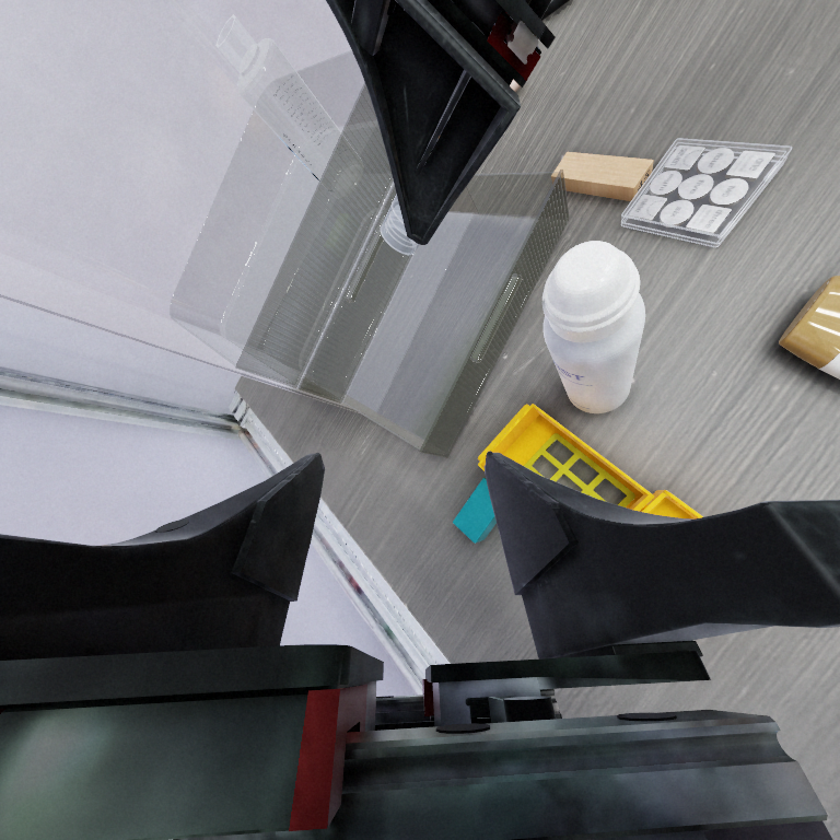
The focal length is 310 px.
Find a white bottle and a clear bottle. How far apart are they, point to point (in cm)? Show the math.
White bottle: pixel (613, 358), depth: about 14.1 cm
Clear bottle: pixel (273, 88), depth: about 19.8 cm
Difference in the image plane: about 25.8 cm
Depth difference = 19.8 - 14.1 = 5.7 cm
Distance = sqrt(difference in the image plane^2 + depth difference^2) = sqrt(25.8^2 + 5.7^2) = 26.4 cm
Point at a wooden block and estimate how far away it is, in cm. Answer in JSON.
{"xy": [593, 176], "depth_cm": 26.3}
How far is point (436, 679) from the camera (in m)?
0.065
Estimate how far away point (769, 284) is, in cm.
20.4
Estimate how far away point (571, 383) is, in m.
0.184
